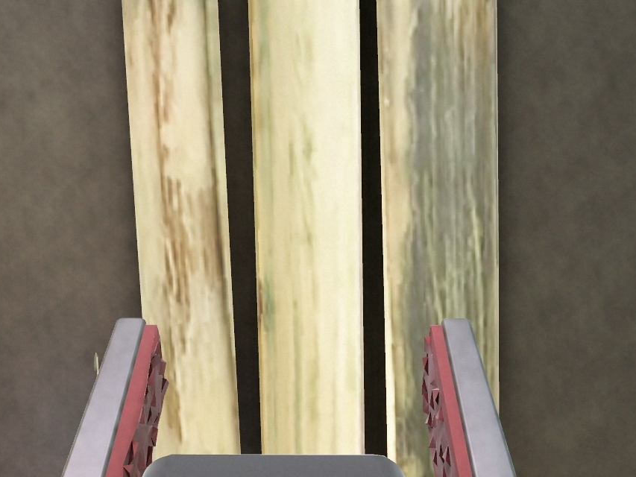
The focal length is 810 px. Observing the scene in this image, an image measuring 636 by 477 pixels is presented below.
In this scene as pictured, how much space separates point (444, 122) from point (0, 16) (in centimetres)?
15.8

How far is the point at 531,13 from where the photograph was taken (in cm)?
28.5

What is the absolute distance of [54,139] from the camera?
0.288 metres

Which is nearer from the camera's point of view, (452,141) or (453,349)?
(453,349)

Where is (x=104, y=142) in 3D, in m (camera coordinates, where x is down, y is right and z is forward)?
(-0.034, -0.076, 0.289)

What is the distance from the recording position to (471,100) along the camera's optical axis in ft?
0.867

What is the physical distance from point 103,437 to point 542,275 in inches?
8.17

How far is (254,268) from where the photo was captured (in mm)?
296

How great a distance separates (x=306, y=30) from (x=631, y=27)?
11.7 cm

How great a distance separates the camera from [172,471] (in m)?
0.070

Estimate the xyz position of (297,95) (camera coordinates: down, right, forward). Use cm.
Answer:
(-4.6, -0.7, 26.2)

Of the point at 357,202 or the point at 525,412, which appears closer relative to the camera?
the point at 357,202

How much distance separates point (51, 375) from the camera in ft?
0.985

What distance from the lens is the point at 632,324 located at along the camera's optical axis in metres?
0.300

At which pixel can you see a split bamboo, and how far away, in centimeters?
(314, 175), 26.6 centimeters

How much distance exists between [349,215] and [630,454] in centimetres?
14.4

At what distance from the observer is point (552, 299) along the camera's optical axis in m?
0.299

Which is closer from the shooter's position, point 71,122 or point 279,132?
point 279,132
